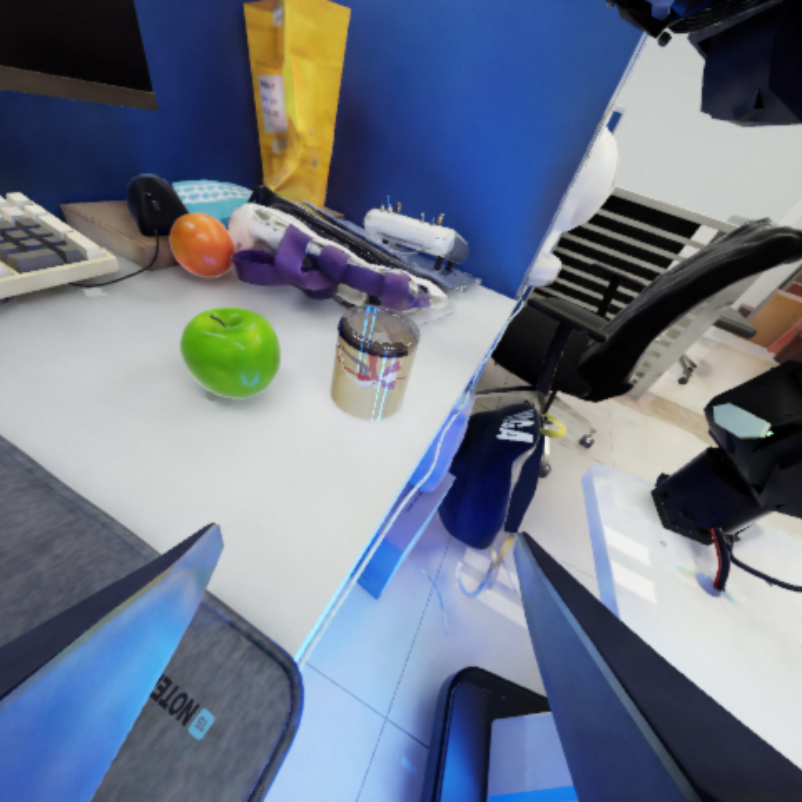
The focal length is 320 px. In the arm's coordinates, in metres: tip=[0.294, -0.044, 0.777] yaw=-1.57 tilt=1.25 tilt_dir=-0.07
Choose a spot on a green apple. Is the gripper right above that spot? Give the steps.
Green apple: pixel (231, 370)
Where the gripper would land: (304, 717)
Offset right in the picture: about -0.117 m
Offset up in the picture: about 0.165 m
Picture right, in the arm's axes = (cos(yaw), sin(yaw)) = (cos(-1.57), sin(-1.57)) = (0.001, -1.000)
Picture up, in the arm's axes = (-sin(yaw), cos(yaw)) = (1.000, 0.001)
Move = offset right * picture right + offset up * picture up = -0.117 * (0.001, -1.000) + 0.165 * (1.000, 0.001) = (0.165, 0.117) m
Goal = tip + move = (0.294, -0.044) + (0.165, 0.117) = (0.459, 0.073) m
Distance to move = sqrt(0.165^2 + 0.117^2) = 0.202 m
Lined up (within 0.02 m)? 0.202 >= 0.02, so no
